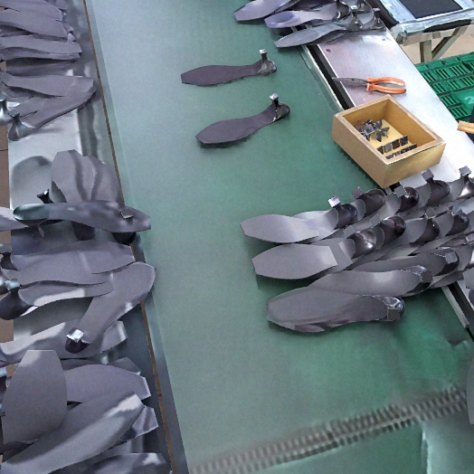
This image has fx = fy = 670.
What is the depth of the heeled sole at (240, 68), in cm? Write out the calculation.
Actual size: about 20.7 cm
Edge pixels: (187, 84), (270, 60)
Size in the image = sqrt((270 - 187)^2 + (84 - 60)^2) = 86 px
Depth = focal length * actual size / size in the image = 670 * 20.7 / 86 = 161.3 cm
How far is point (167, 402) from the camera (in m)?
1.008
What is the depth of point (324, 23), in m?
1.744
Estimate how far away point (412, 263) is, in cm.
116.9
